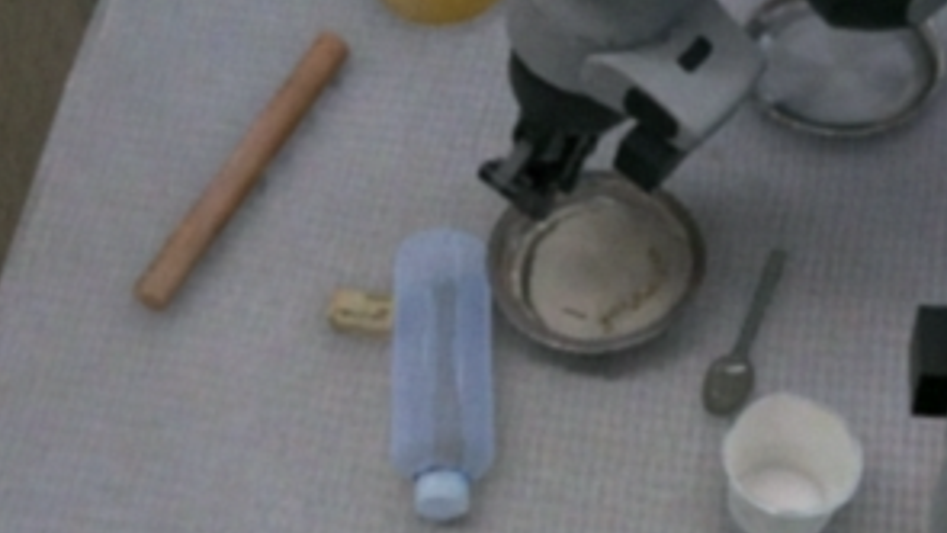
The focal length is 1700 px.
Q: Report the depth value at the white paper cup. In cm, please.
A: 98.7 centimeters
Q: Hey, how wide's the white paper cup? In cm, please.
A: 7.2 centimeters
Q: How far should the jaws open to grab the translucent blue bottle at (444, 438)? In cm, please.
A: 5.9 centimeters
